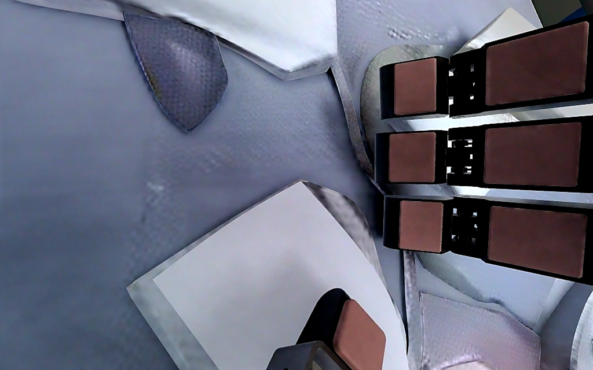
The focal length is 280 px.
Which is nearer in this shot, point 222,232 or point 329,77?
point 222,232

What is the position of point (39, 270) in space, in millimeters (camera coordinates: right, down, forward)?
(-92, 31, 100)

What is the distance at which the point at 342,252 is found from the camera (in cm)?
14.0

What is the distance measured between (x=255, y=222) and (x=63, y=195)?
76 mm

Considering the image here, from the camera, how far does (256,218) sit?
130 mm

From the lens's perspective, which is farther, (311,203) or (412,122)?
(412,122)

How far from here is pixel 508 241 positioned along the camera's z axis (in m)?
0.117

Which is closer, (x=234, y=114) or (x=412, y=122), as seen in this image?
(x=234, y=114)

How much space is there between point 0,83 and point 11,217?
56mm

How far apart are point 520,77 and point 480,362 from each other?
141 millimetres

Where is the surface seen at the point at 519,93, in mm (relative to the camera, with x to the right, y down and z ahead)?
(87, -35, 109)

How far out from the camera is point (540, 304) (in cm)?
18.3

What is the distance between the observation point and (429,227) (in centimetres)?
13.2

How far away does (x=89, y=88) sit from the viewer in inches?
4.94

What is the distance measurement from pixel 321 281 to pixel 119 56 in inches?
5.68

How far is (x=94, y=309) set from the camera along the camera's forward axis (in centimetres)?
10.3

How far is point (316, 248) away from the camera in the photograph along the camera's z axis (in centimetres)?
13.6
